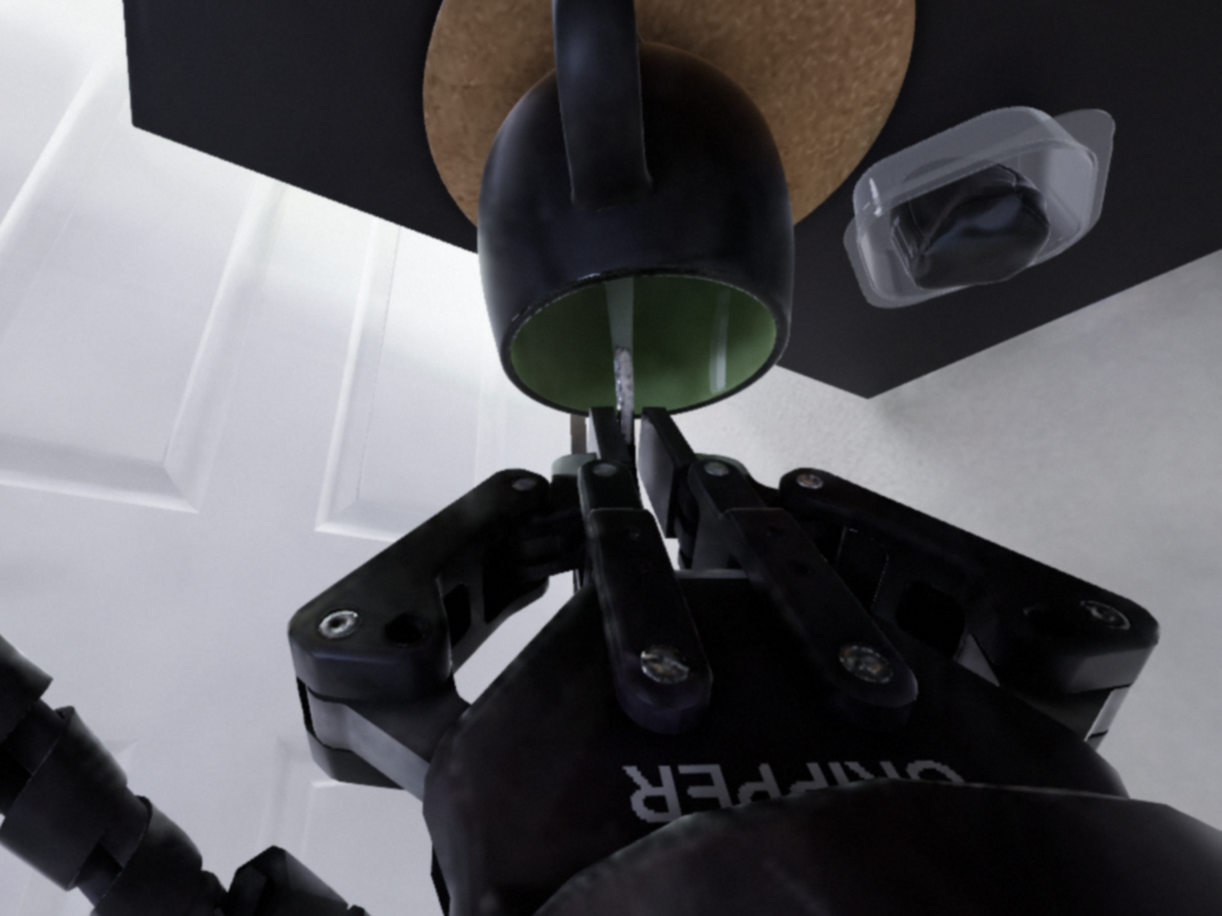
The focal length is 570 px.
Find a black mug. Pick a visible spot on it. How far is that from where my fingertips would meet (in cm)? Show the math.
Where the fingertips would meet: pixel (627, 438), depth ≈ 17.1 cm
Black mug: pixel (601, 165), depth ≈ 13.2 cm
Forward = object depth - fingertip depth = 13.2 - 17.1 = -3.9 cm
Right of the fingertips ≈ -1.1 cm
Down from the fingertips ≈ -6.6 cm
Total distance = √(forward² + right² + down²) = √((-3.9)² + (-1.1)² + (-6.6)²) = 7.7 cm
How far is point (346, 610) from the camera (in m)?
0.084
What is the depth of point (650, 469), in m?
0.155
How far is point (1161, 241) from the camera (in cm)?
29.6
